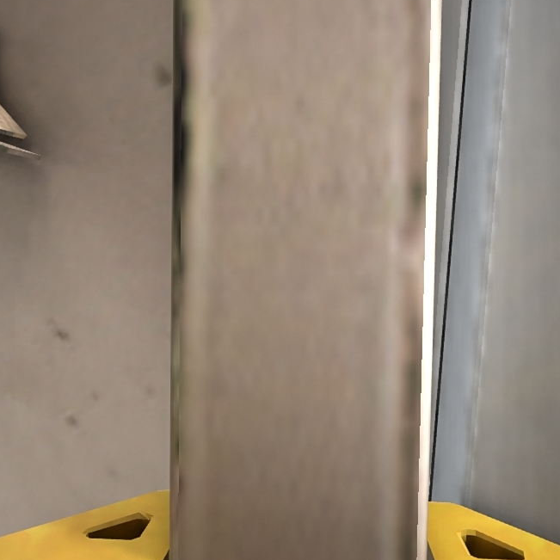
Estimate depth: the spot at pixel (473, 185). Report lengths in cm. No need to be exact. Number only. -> 10
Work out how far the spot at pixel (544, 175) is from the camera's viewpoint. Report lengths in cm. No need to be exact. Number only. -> 9
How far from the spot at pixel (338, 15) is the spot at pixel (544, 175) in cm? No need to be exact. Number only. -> 4
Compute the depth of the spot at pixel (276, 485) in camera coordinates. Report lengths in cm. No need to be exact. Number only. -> 7
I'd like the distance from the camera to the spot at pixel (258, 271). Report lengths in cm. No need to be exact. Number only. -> 7
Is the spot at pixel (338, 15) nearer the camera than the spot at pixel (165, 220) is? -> Yes.
